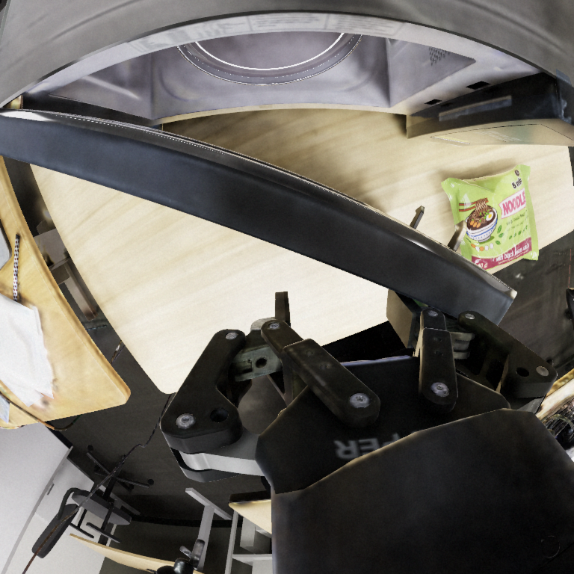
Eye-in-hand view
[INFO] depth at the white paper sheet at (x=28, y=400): 17.8 inches
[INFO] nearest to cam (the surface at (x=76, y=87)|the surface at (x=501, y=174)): the surface at (x=76, y=87)
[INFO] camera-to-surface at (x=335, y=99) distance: 10.3 inches
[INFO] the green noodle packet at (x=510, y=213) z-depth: 12.0 inches
